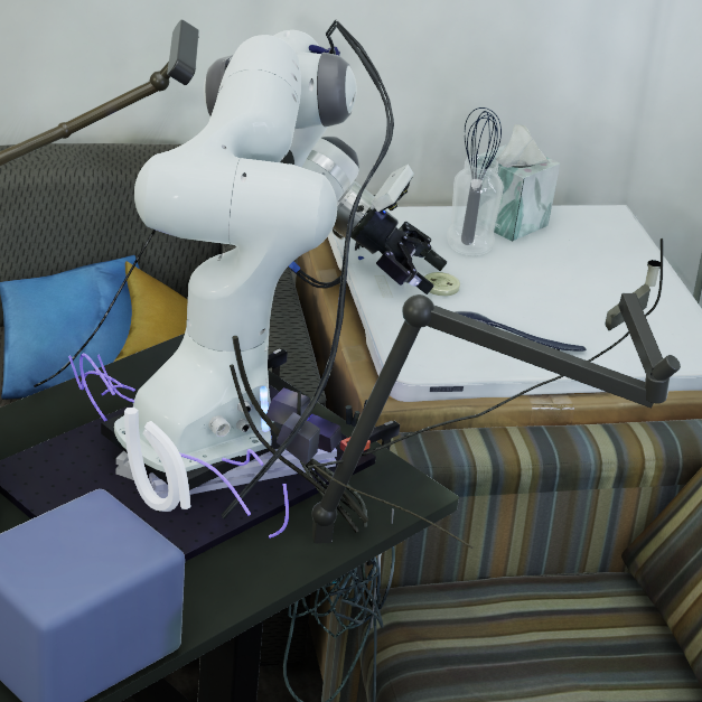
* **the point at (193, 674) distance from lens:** 10 feet
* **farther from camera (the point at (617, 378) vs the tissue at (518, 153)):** the tissue at (518, 153)
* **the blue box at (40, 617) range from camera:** 6 feet
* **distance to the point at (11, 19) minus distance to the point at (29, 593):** 4 feet
